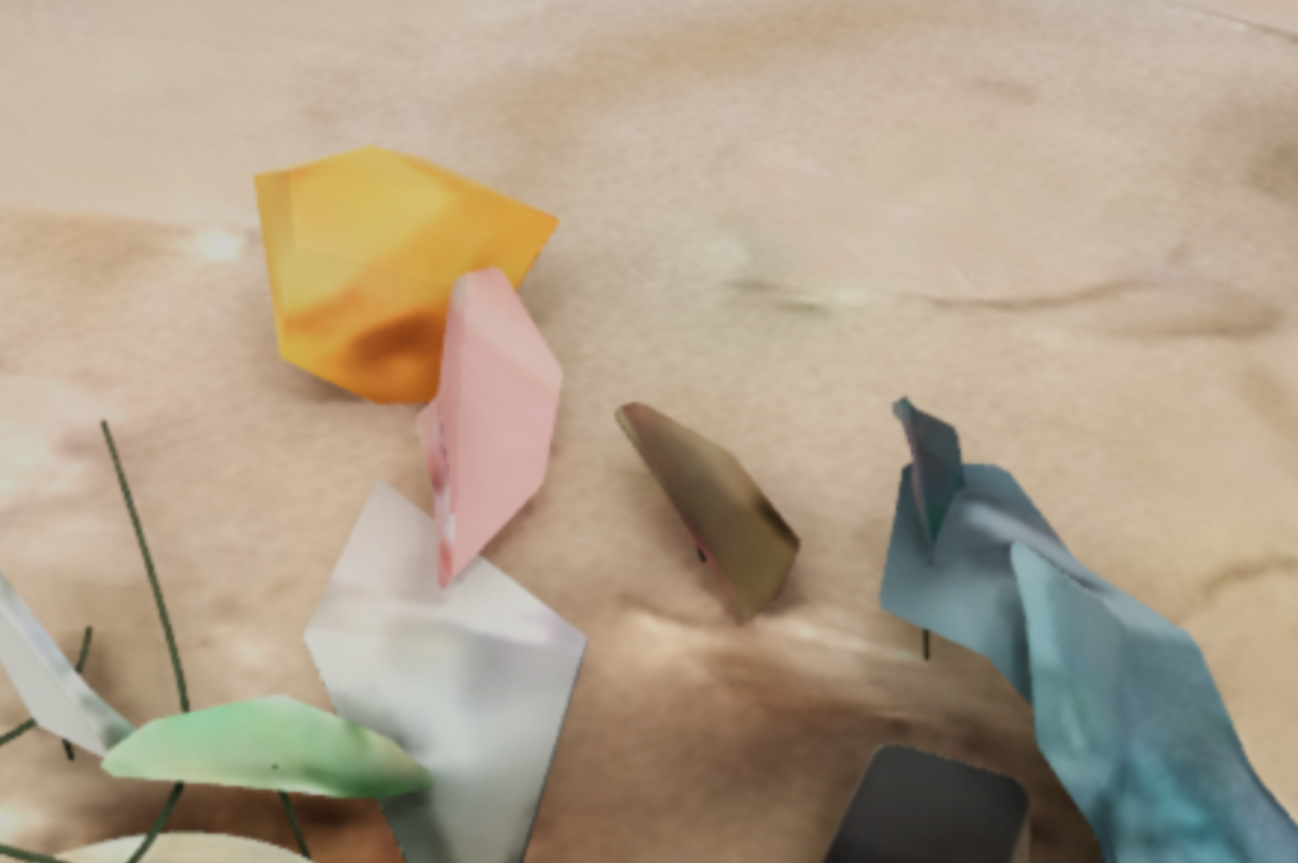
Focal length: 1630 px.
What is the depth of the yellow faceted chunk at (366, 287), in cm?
31.9
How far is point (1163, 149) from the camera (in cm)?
40.7
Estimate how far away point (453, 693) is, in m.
0.263
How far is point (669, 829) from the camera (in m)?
0.243
